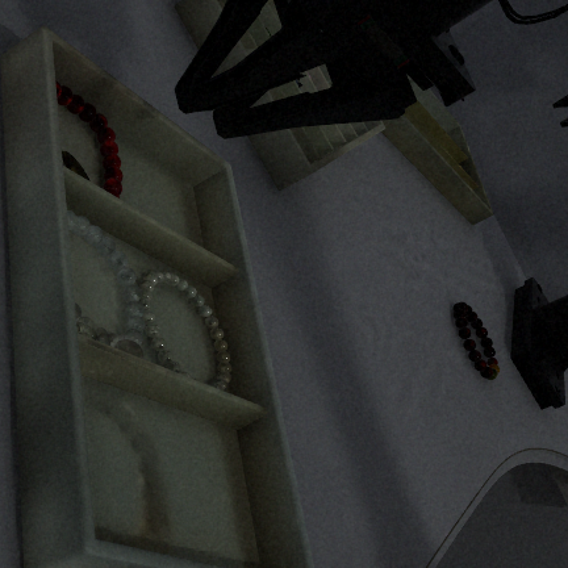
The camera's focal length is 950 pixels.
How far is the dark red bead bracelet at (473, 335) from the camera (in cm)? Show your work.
Actual span ≈ 7.2 cm
Edges: (457, 302), (495, 378)
Span in the image = sqrt((495 - 457)^2 + (378 - 302)^2) = 85 px
Depth = focal length * actual span / span in the image = 950 * 7.2 / 85 = 80.5 cm
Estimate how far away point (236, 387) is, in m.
0.440
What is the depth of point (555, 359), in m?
0.977
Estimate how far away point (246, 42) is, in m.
0.638
